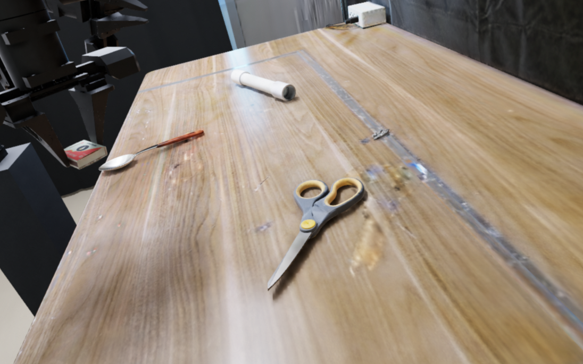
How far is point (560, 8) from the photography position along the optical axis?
631mm

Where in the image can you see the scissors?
[309, 222]

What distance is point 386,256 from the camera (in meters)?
0.44

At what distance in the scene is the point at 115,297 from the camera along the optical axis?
460 millimetres

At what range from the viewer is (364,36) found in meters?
1.18

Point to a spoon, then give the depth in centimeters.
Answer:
(122, 162), 76.5 centimeters

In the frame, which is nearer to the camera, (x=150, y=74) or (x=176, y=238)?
(x=176, y=238)

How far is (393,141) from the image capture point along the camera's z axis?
639 mm

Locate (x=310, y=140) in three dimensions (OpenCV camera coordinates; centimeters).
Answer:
(3.1, -6.7, 69.6)

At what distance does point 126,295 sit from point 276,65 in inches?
31.36

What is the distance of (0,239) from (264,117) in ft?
2.17

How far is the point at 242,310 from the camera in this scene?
0.41 meters

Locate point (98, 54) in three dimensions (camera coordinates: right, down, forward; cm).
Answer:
(-21.1, -13.9, 46.2)

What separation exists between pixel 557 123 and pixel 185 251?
1.693 ft

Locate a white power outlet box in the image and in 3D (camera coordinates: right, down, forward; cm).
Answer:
(368, 14), at (21.8, -47.6, 123.4)

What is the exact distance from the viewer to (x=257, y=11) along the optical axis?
245.8 cm

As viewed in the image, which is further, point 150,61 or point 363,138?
point 150,61

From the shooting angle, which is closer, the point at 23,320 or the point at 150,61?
the point at 23,320

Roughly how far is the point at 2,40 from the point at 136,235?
0.27m

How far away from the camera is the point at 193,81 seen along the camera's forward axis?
1.15 metres

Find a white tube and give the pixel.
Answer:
(277,91)
